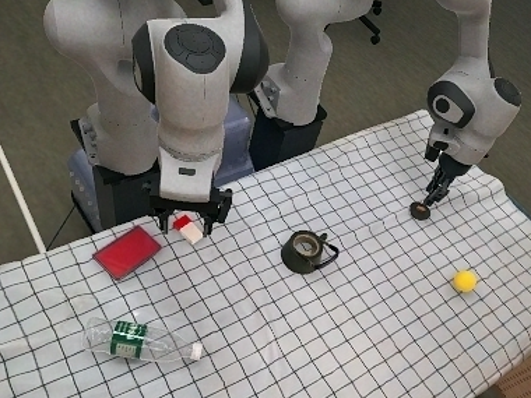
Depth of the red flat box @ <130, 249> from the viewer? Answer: Roughly 1022mm
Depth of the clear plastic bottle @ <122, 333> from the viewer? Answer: Roughly 866mm
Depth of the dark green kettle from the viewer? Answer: Roughly 1069mm
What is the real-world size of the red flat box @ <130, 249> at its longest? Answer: Roughly 125mm
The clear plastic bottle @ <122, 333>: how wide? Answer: Roughly 63mm
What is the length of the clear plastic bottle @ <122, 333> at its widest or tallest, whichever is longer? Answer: Roughly 198mm
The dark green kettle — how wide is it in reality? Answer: Roughly 123mm
